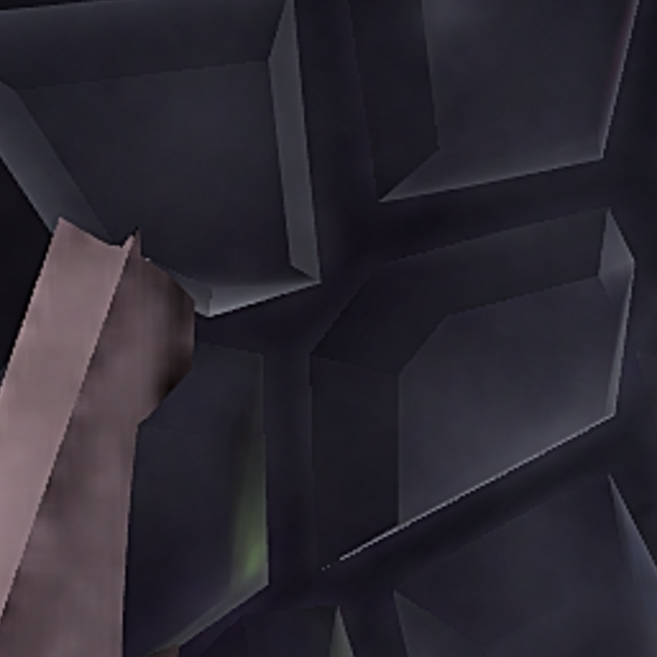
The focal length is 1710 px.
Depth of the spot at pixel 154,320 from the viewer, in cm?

14.7 centimeters

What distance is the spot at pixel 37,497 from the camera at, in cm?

14.1 centimeters

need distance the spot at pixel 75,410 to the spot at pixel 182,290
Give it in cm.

1.6 centimeters

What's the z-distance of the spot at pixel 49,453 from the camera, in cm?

14.1 centimeters

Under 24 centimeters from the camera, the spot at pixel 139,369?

Yes

